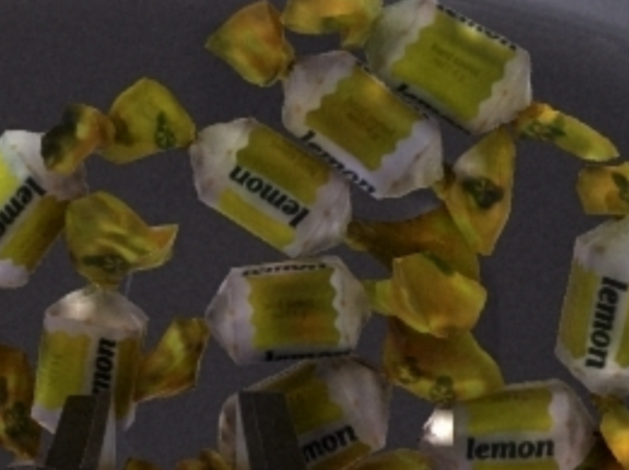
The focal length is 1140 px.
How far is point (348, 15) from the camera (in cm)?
16.3
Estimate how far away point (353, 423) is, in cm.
17.1
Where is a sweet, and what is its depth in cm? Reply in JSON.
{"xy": [71, 350], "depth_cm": 17.4}
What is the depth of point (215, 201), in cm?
17.1
